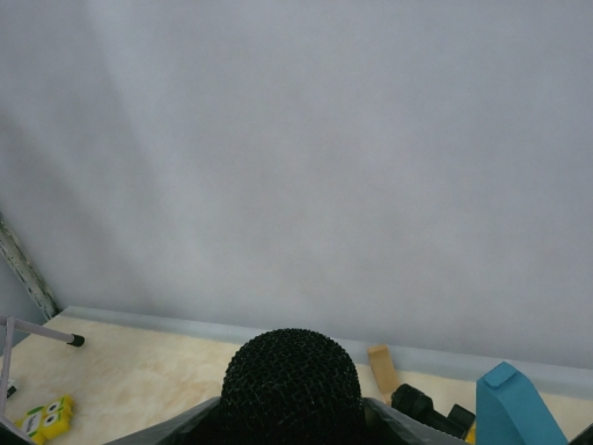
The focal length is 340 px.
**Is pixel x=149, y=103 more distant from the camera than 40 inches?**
Nope

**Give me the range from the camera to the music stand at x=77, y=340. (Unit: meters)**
Roughly 0.578 meters.

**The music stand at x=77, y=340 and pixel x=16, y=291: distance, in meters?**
I'd say 0.244 meters.

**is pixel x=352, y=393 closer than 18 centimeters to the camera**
Yep

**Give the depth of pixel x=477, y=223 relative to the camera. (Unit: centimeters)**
It's roughly 33.5 centimeters from the lens.

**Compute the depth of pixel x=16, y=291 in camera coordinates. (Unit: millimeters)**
It's about 699 millimeters away.

